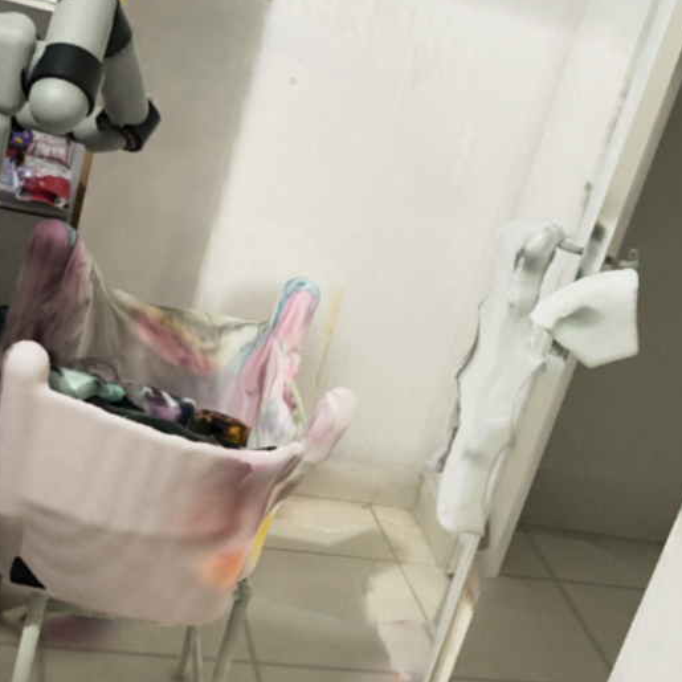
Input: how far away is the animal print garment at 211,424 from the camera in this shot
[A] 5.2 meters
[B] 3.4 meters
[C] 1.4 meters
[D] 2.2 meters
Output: D
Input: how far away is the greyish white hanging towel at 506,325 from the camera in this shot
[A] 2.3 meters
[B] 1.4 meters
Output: A
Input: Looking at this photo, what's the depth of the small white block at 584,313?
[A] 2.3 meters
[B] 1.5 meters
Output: A
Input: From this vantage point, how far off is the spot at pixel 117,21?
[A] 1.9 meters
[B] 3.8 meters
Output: A
